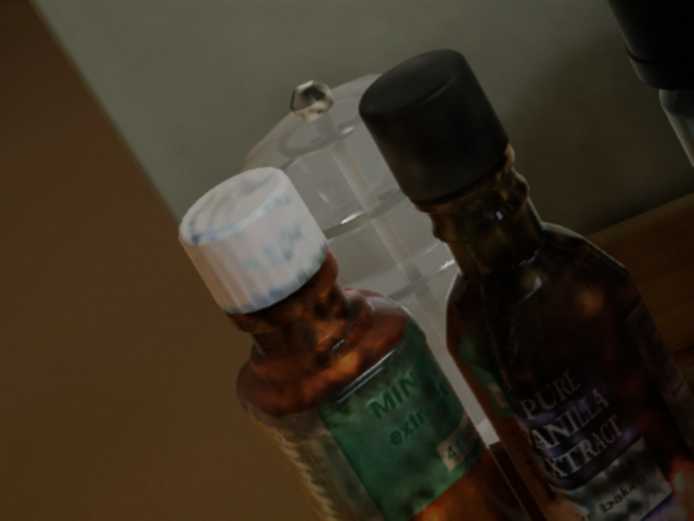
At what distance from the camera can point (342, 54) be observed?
511 millimetres

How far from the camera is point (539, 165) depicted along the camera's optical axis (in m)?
0.53

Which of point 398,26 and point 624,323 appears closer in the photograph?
point 624,323

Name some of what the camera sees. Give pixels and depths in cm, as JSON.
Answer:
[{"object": "dark bottle", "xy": [591, 376], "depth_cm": 41.4}]

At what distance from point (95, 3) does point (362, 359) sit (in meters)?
0.15

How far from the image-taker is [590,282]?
1.345 feet

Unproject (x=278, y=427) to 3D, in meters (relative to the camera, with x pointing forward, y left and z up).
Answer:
(0.409, 0.015, -0.036)

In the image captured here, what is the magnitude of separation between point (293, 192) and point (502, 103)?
129 millimetres

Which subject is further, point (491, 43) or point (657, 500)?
point (491, 43)

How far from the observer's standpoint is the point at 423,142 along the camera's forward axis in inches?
15.26

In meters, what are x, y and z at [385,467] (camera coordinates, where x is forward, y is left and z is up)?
(0.413, -0.008, -0.045)

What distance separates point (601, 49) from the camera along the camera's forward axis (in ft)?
1.66

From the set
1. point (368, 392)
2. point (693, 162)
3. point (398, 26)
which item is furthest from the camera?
point (398, 26)

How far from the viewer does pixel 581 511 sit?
1.391 feet

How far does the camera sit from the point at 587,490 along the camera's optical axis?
0.42m

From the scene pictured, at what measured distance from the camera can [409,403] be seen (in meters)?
0.41

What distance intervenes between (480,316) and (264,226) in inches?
2.02

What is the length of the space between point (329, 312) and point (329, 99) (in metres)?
0.07
